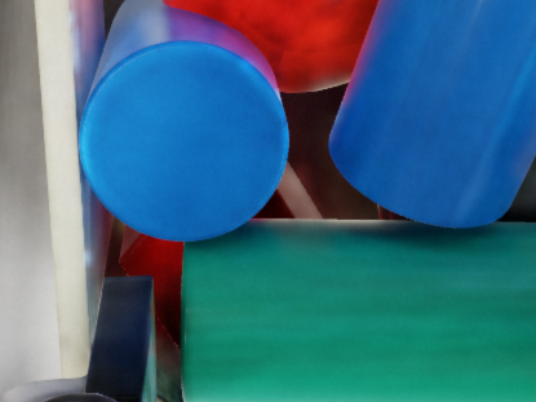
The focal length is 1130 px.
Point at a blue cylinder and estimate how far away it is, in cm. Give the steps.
Position in the image: (199, 141)
Edge pixels: (121, 220), (239, 32)
Span in the image = sqrt((239 - 121)^2 + (220 - 32)^2) = 222 px
Physical span ≈ 3.2 cm
Depth = focal length * physical span / span in the image = 1130 * 3.2 / 222 = 16.3 cm
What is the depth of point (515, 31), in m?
0.142
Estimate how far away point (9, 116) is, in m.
0.223
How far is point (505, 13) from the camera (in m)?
0.141
